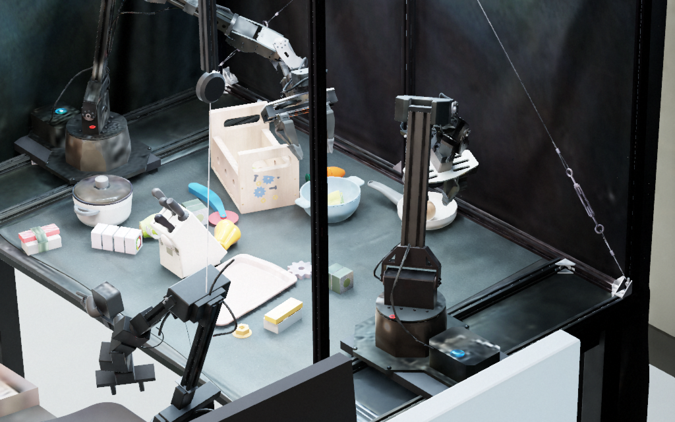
Please estimate how far the white sushi slice at x=105, y=234 lies from point x=467, y=287.
[a] 108 cm [b] 46 cm [c] 167 cm [d] 70 cm

d

Please report the distance between the lens and the white sushi slice at x=105, y=234.
[a] 234 cm [b] 65 cm [c] 442 cm [d] 124 cm

c

does the pot lid at x=99, y=192 sit further than 200 cm away from the lens
[a] Yes [b] No

a

Distance from camera to point x=431, y=72: does it exceed 700 cm?
[a] Yes [b] No

b

How much distance separates the camera from point x=467, y=287?
[a] 610 cm [b] 215 cm [c] 304 cm [d] 431 cm

d

Of point x=352, y=134 and point x=662, y=25, which is a longer way from the camera?
[a] point x=662, y=25 [b] point x=352, y=134

b

Say how far point x=610, y=258 is from the pot lid at x=99, y=192.
[a] 100 cm [b] 197 cm [c] 389 cm

a

